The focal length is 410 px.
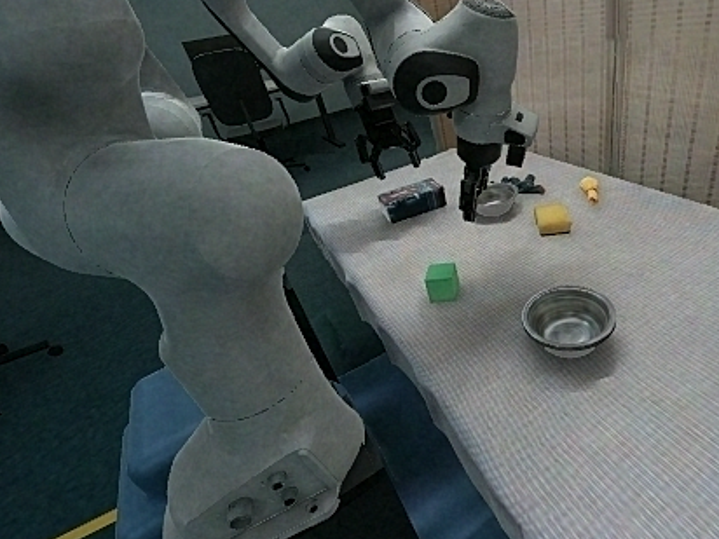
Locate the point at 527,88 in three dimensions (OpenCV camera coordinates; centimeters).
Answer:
(56.4, -58.8, 118.5)

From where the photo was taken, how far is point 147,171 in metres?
0.308

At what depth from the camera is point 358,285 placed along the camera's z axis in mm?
867

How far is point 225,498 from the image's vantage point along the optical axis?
464 mm

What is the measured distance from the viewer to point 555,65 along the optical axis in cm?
105.8

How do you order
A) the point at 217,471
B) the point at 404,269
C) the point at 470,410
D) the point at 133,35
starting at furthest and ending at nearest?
the point at 404,269
the point at 470,410
the point at 217,471
the point at 133,35

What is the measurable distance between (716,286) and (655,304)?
110 millimetres

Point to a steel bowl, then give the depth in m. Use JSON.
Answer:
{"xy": [576, 325], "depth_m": 0.551}

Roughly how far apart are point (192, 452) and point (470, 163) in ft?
1.655

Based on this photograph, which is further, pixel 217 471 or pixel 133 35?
pixel 217 471

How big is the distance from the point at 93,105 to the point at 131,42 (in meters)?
0.056

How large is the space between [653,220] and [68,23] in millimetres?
878

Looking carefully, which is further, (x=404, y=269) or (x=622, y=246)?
(x=404, y=269)

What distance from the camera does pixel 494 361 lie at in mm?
568

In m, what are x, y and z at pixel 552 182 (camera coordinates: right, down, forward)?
(0.541, -0.240, 0.988)

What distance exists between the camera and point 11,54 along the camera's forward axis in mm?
289

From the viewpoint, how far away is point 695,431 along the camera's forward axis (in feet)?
1.215

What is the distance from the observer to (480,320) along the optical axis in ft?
2.136
